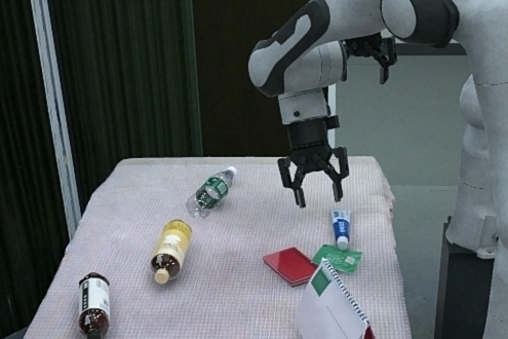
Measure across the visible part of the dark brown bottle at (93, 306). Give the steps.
Actual size ≈ 5.6 cm
Endpoints: (79, 306), (109, 306)
Size in the image = 109 - 79 = 30 px
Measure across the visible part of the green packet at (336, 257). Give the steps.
Actual size ≈ 9.0 cm
Endpoints: (316, 252), (358, 263)
Size in the image = sqrt((358 - 316)^2 + (263 - 252)^2) = 43 px
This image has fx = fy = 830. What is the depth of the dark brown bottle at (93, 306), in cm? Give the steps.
Distance from the camera = focal length * actual size / size in the image = 830 * 5.6 / 30 = 154.9 cm
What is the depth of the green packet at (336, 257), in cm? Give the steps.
Distance from the camera = focal length * actual size / size in the image = 830 * 9.0 / 43 = 173.7 cm
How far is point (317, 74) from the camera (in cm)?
148.2
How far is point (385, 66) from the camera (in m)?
1.810
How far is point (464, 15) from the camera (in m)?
1.100
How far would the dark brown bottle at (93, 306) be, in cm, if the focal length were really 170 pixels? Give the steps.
Distance from the camera = focal length * actual size / size in the image = 170 * 5.6 / 30 = 31.7 cm
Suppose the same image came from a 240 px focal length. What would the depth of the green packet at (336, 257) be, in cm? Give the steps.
Distance from the camera = focal length * actual size / size in the image = 240 * 9.0 / 43 = 50.2 cm
